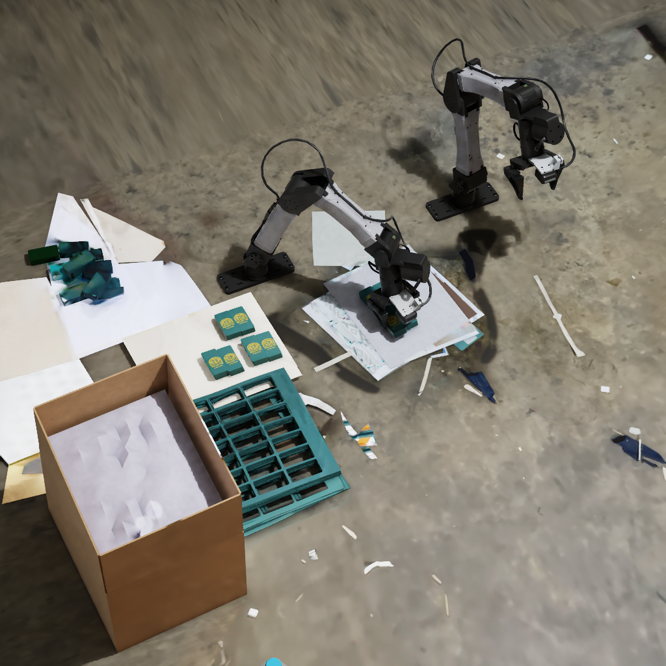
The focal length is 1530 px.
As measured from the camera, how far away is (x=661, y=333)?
3.946 m

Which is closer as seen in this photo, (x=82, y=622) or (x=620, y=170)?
(x=82, y=622)

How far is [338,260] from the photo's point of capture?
4081 mm

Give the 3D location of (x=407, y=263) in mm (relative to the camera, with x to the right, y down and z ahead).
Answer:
(183, -171, 3768)

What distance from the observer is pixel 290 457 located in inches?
145.39

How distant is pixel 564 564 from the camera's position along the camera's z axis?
11.549 ft

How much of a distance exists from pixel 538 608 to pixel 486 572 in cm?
14.5

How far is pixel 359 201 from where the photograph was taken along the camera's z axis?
13.839ft

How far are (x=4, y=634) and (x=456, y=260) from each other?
1.532 m

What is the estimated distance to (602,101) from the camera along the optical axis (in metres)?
4.479

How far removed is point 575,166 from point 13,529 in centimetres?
186.1

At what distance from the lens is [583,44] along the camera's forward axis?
4.634 m

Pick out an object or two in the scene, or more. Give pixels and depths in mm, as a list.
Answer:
- teal die cut tray (304, 423): 3697 mm
- brown cardboard box (146, 600): 3259 mm

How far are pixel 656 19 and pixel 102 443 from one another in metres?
2.376

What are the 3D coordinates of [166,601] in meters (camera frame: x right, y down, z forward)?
(-0.360, 0.579, 3.304)

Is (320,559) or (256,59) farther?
(256,59)

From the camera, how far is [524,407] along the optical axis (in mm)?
3794

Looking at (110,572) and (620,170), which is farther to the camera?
(620,170)
